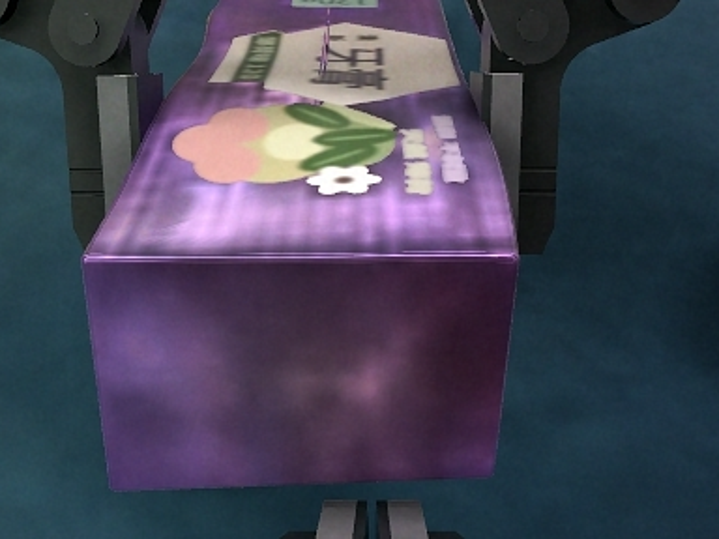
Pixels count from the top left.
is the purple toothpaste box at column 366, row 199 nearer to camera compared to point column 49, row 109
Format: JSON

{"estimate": true}

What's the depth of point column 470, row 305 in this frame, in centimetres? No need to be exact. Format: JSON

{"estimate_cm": 13}

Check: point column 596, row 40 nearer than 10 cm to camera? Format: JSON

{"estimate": false}

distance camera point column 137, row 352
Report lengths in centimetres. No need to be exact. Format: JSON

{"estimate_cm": 14}

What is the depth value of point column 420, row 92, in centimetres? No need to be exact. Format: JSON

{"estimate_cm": 18}

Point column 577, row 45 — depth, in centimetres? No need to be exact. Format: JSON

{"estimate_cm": 17}

